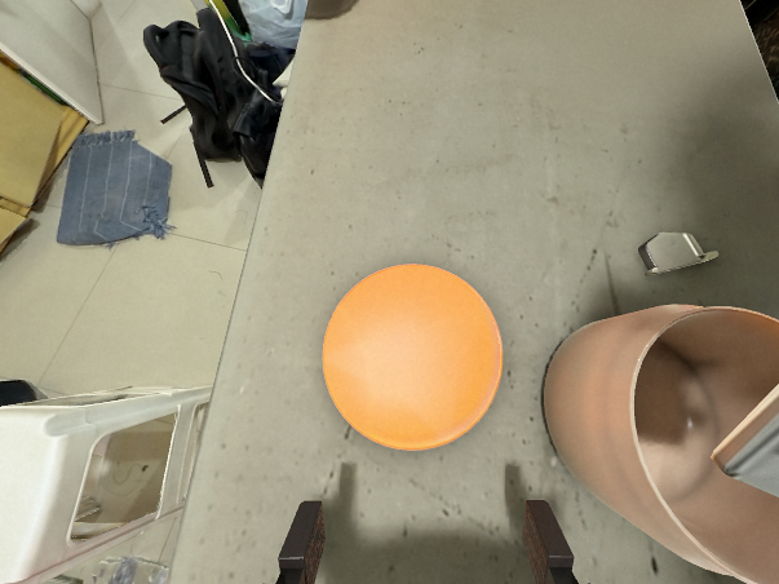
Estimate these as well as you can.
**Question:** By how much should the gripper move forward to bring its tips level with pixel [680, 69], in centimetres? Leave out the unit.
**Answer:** 17.5

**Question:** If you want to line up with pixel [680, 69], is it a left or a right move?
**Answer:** right

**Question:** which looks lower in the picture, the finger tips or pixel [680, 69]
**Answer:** the finger tips

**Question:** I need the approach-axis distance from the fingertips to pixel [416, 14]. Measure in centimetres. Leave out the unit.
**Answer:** 20.1

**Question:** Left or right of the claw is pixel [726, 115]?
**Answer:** right

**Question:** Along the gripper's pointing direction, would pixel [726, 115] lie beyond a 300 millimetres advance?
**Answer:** no

